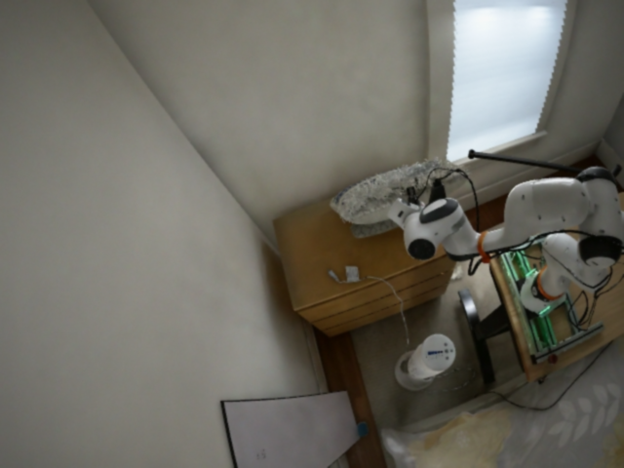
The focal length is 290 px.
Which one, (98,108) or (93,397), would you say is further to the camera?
(98,108)

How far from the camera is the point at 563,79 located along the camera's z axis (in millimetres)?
1134

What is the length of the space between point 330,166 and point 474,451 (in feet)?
4.59

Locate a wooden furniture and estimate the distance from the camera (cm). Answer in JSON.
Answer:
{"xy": [346, 328], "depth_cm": 170.5}

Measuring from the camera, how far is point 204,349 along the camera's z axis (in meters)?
0.68

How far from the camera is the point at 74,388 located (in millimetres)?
289

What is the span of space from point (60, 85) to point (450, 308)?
83.27 inches

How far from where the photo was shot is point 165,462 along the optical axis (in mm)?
375

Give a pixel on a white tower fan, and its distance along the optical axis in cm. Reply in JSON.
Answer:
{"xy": [436, 360], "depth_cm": 78.4}

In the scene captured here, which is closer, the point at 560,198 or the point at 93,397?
the point at 93,397

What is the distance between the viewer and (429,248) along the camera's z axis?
673mm

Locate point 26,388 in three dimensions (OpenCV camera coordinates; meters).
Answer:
(-0.366, 0.198, 0.212)

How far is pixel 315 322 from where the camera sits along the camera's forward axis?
1.44 metres

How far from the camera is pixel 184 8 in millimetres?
637

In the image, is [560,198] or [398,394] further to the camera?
[398,394]

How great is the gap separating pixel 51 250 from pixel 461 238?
33.88 inches

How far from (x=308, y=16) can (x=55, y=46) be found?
29.03 inches

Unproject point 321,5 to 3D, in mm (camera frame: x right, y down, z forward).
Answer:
(29, -728, 742)

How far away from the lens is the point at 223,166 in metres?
1.20
